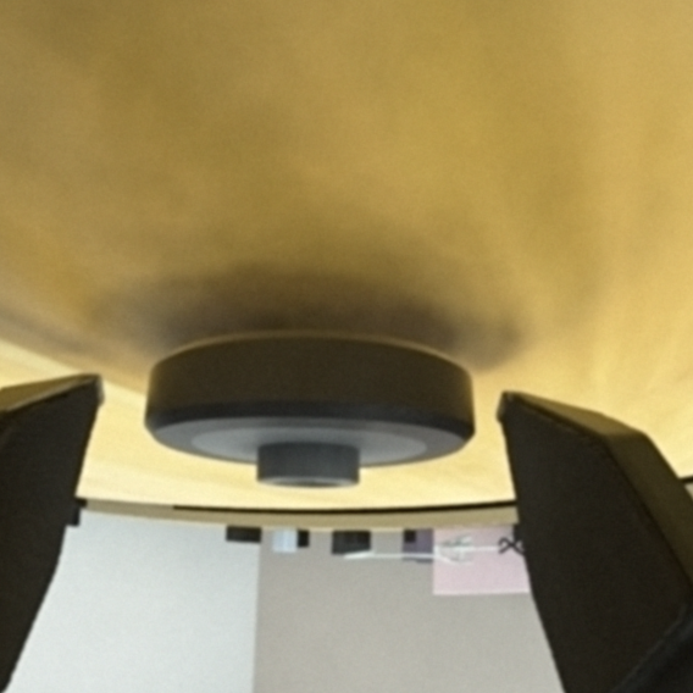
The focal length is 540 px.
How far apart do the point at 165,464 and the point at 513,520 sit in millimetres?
621

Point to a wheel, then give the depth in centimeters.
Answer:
[404,404], 5.8 centimeters

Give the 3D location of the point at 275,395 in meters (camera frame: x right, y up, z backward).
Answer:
(-0.007, -0.005, -0.056)

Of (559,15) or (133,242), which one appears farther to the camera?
(133,242)

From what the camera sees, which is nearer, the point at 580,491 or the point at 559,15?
the point at 559,15

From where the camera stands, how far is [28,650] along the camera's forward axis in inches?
34.78

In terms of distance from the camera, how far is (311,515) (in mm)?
857

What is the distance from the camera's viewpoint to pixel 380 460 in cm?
8.7

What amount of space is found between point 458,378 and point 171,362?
3.5 centimetres

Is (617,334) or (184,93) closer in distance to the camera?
(184,93)

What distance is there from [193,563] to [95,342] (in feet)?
5.116

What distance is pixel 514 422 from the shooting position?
0.083 m

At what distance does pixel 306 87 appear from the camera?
0.033m

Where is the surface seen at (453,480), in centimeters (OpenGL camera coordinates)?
(5.8, -7.1, -27.8)

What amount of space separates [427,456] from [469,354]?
0.69 inches

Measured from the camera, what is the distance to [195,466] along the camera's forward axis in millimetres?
234

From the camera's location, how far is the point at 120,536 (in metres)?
1.206

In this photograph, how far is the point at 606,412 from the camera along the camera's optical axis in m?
0.133
